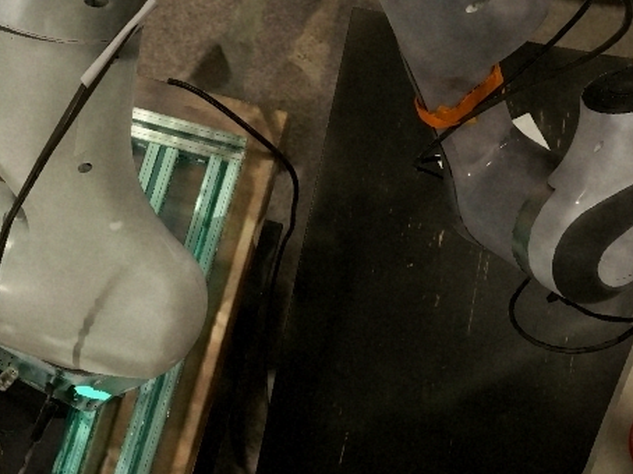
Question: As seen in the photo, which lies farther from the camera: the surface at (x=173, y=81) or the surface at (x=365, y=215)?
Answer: The surface at (x=365, y=215).

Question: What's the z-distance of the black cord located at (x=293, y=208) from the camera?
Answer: 1.22 m.

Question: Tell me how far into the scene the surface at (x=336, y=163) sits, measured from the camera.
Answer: 1.39 m.

